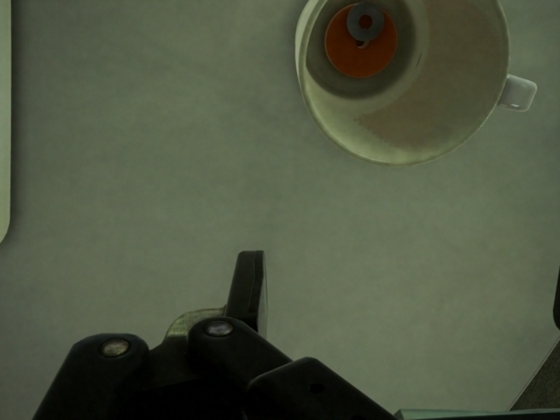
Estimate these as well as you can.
More than 8.4 millimeters wide: is that true of the washer?
a: No b: Yes
Answer: b
depth from camera for the washer
a: 316 millimeters b: 606 millimeters c: 1163 millimeters d: 2234 millimeters
Answer: a
How far do you reckon the orange disc located at (339, 39) is from the washer located at (365, 35)?
a: 24 millimeters b: 13 millimeters
Answer: b
